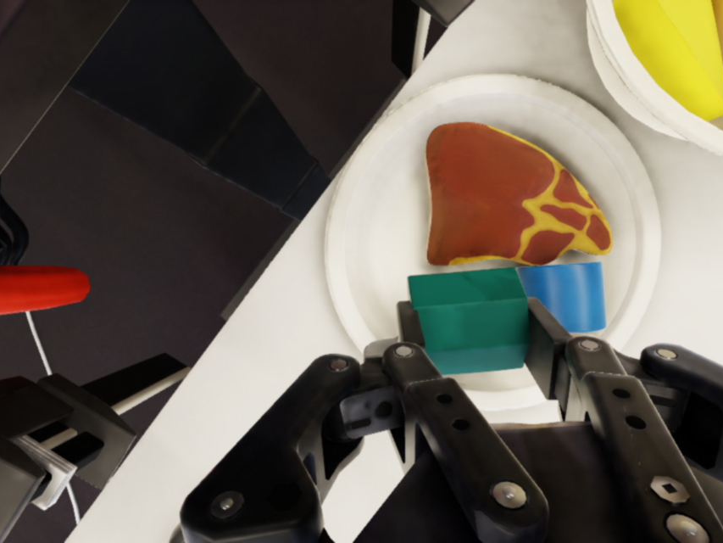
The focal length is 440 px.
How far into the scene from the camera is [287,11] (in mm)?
967

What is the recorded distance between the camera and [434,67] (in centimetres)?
20.9

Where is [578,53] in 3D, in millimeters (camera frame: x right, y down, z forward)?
(105, -105, 205)

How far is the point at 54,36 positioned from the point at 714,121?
25.0 cm

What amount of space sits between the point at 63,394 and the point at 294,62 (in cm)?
96.1

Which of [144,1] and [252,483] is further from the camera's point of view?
[144,1]

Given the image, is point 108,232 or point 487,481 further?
point 108,232

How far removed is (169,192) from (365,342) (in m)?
0.921

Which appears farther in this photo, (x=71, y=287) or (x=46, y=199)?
(x=46, y=199)

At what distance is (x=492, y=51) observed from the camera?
0.680ft

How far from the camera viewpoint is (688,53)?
0.161 m

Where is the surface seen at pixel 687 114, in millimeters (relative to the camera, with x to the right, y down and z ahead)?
(112, -54, 145)

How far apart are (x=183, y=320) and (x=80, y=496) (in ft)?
1.512

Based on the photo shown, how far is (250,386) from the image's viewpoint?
0.216 metres

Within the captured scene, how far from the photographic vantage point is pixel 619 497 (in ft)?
0.239

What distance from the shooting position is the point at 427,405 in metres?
0.091

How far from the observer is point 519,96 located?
19.1 cm
